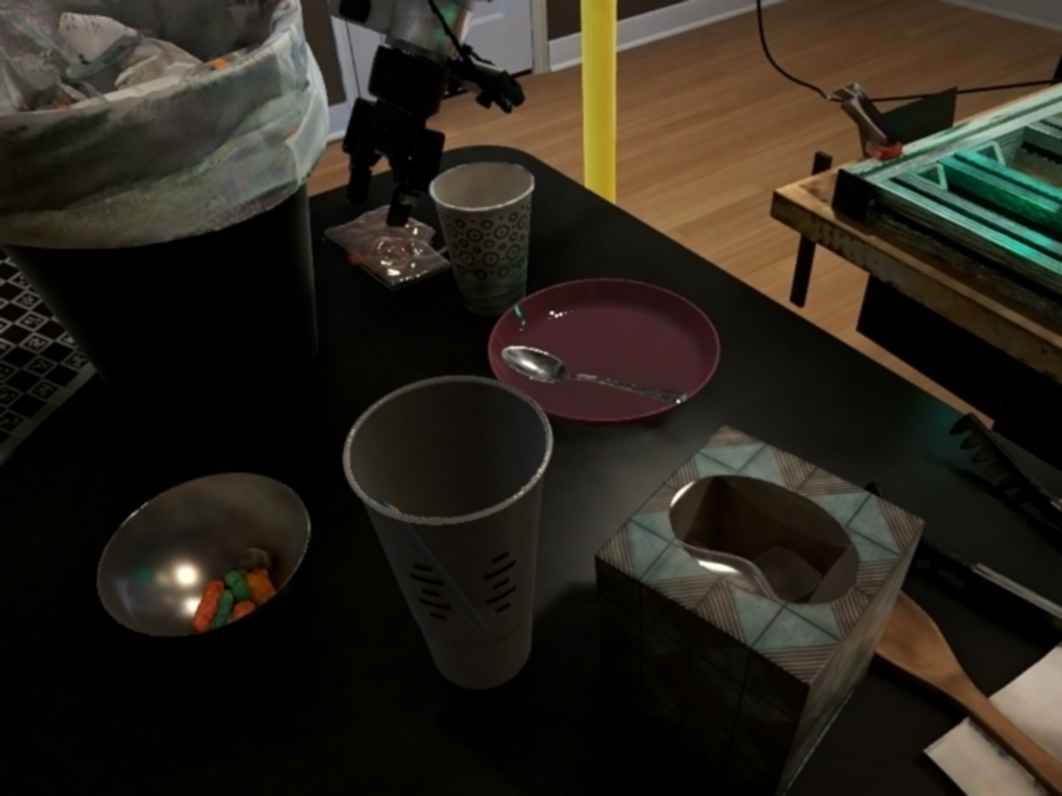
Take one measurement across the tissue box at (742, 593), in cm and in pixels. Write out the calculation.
Physical span: about 16.9 cm
Edge pixels: (648, 735), (825, 471)
Span in the image = sqrt((825 - 648)^2 + (735 - 471)^2) = 318 px
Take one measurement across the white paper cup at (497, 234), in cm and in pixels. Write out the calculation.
Physical span: about 7.3 cm
Edge pixels: (448, 250), (529, 225)
Span in the image = sqrt((529 - 448)^2 + (250 - 225)^2) = 85 px
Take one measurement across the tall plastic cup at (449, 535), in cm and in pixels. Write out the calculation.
Physical span: about 8.3 cm
Edge pixels: (390, 564), (541, 492)
Span in the image = sqrt((541 - 390)^2 + (564 - 492)^2) = 167 px
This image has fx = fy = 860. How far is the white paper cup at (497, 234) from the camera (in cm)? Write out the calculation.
Distance from the camera = focal length * physical span / span in the image = 860 * 7.3 / 85 = 73.9 cm
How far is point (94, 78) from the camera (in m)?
0.67
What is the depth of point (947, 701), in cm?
46.9
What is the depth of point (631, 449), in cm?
63.6
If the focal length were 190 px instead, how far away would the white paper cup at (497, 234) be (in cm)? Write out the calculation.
Distance from the camera = focal length * physical span / span in the image = 190 * 7.3 / 85 = 16.3 cm
